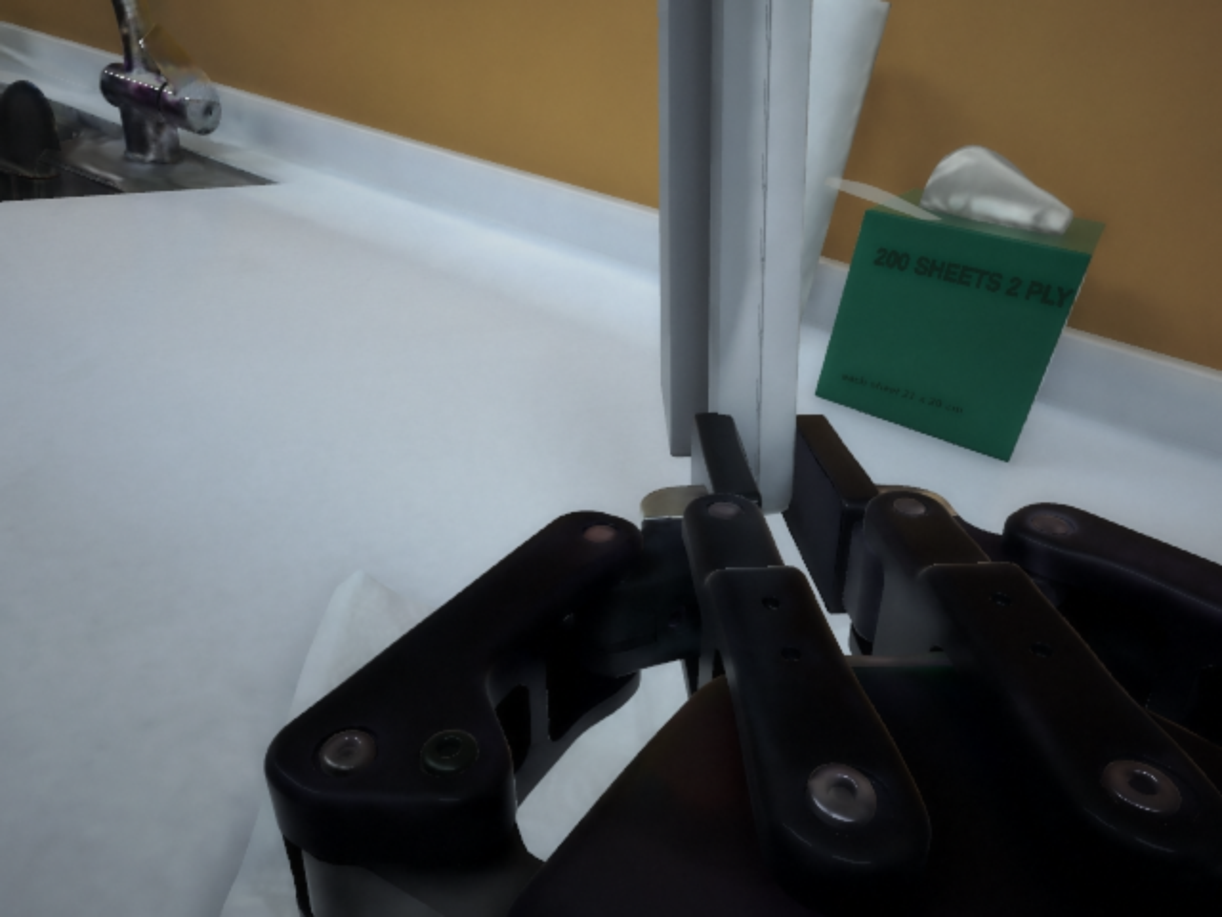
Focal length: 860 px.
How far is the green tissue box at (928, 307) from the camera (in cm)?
46.3
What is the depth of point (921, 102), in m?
0.576
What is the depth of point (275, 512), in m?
0.324
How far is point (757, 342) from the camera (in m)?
0.156
